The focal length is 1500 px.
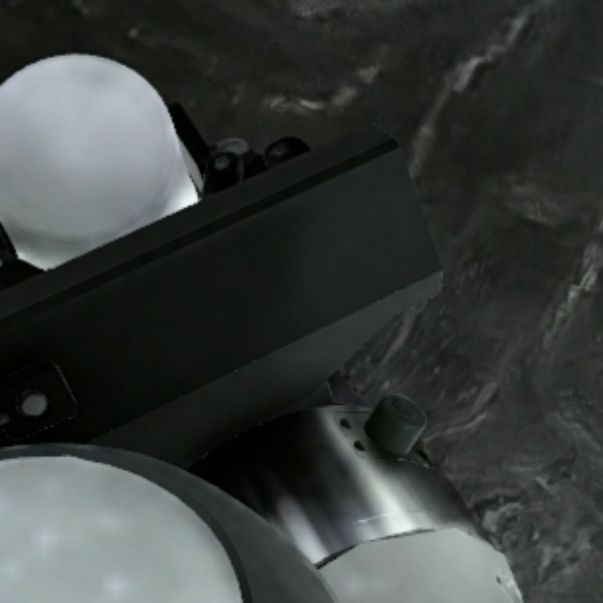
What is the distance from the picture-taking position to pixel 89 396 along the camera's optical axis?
1.118 ft

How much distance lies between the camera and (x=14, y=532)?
22.8 cm

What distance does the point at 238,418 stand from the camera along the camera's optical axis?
1.206 ft

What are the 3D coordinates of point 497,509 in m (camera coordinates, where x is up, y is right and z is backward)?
(-0.085, 0.080, -0.611)

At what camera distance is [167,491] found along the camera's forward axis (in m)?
0.241

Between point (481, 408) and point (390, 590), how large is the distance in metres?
0.286

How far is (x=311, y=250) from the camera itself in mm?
345

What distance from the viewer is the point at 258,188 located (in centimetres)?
34.6

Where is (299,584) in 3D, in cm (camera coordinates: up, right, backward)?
(-4.6, 0.0, -24.3)

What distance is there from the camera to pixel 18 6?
0.601 meters

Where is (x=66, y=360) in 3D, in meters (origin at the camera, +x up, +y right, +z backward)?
(-0.013, -0.052, -0.336)

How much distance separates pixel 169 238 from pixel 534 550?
322 millimetres

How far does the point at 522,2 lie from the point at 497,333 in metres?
0.142

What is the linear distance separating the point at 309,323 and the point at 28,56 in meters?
0.290

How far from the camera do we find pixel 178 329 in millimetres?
342

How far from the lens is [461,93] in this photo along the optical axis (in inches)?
24.61
